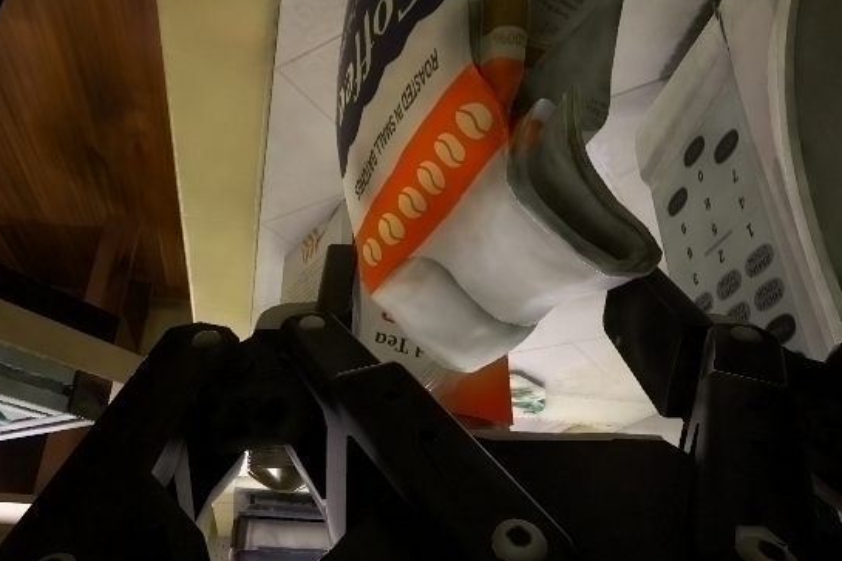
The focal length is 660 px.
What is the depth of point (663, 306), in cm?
13.2
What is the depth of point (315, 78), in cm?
33.2
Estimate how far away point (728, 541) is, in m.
0.069
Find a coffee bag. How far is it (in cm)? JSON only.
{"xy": [476, 164], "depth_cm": 16.2}
